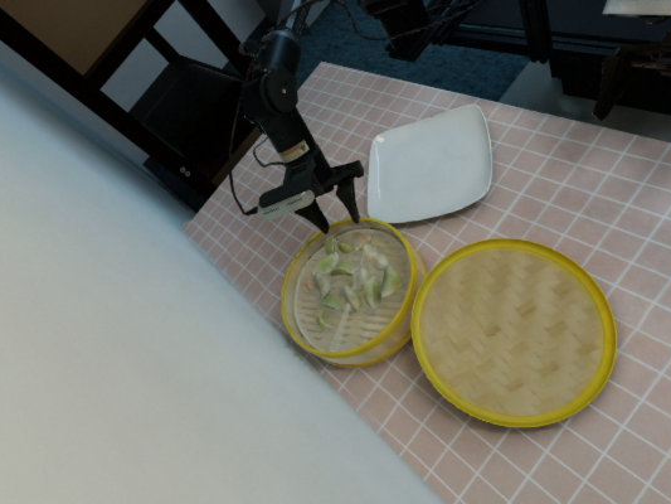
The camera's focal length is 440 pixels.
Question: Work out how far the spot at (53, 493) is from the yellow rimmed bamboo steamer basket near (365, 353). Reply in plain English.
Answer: About 55.6 centimetres apart.

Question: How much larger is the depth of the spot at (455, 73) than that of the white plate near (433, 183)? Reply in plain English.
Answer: My estimate is 118.2 centimetres.

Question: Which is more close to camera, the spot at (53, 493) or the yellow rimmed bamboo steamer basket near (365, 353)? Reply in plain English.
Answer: The spot at (53, 493) is nearer.

